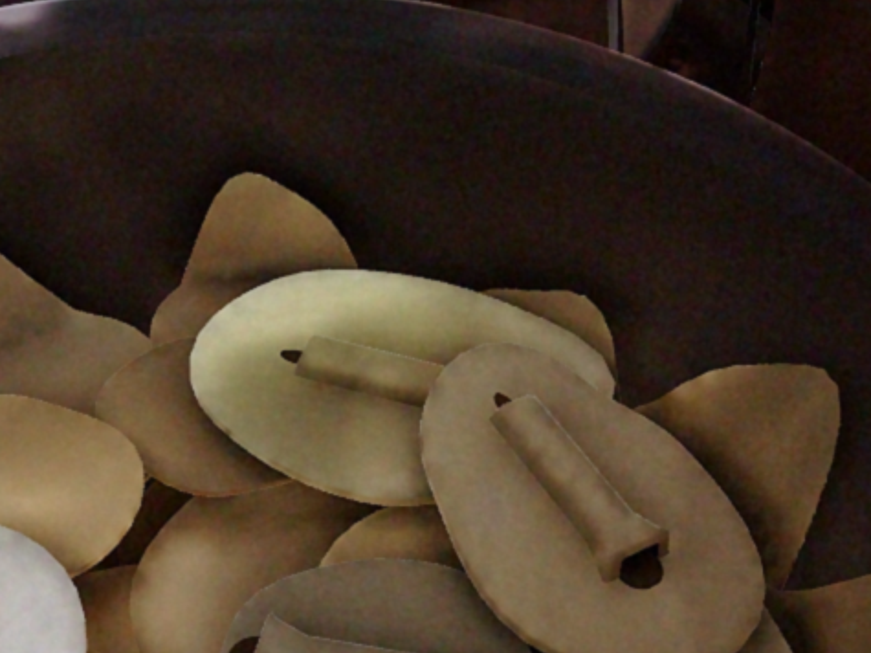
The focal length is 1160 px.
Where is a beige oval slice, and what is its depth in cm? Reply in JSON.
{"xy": [549, 538], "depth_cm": 21.1}
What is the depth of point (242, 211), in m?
0.264
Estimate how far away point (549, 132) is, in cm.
24.8
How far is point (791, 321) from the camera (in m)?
0.227
